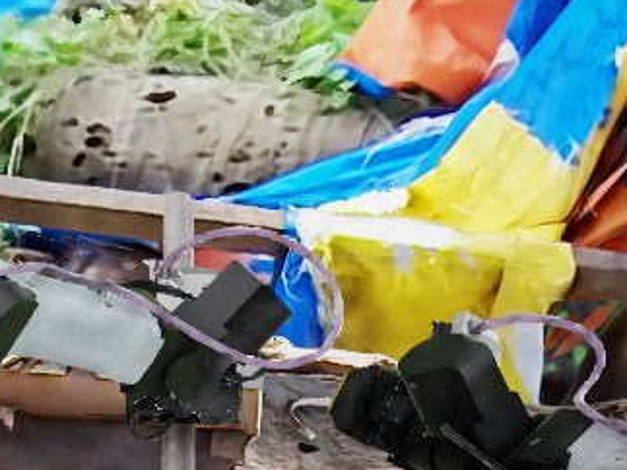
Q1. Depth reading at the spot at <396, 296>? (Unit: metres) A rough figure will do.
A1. 2.7

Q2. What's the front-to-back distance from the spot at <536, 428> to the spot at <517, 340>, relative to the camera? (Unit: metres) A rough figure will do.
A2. 0.9

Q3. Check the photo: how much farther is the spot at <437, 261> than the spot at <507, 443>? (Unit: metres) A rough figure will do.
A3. 0.9

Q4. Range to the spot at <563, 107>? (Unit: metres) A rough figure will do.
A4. 3.0

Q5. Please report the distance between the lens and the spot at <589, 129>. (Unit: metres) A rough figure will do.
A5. 2.9

